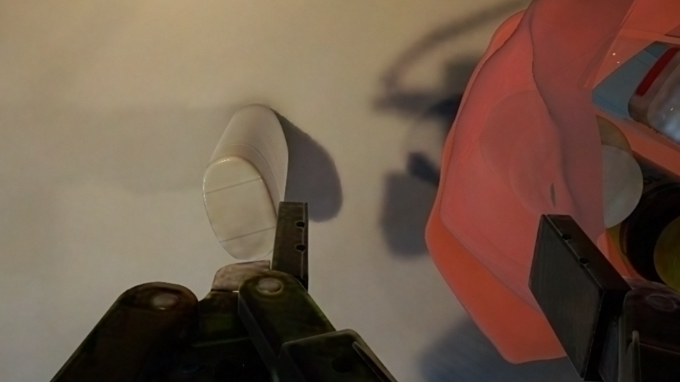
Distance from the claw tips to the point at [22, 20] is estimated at 11.1 inches.
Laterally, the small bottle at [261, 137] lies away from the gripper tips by 1.9 inches to the left.
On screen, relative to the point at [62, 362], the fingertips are higher.
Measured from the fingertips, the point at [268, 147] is 5.6 inches away.
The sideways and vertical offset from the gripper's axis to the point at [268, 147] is 1.8 inches to the left and 0.9 inches down.
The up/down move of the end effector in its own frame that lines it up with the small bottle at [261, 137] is 0.8 inches down.
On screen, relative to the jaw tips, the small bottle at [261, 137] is higher.
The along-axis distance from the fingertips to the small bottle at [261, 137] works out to 5.3 inches.
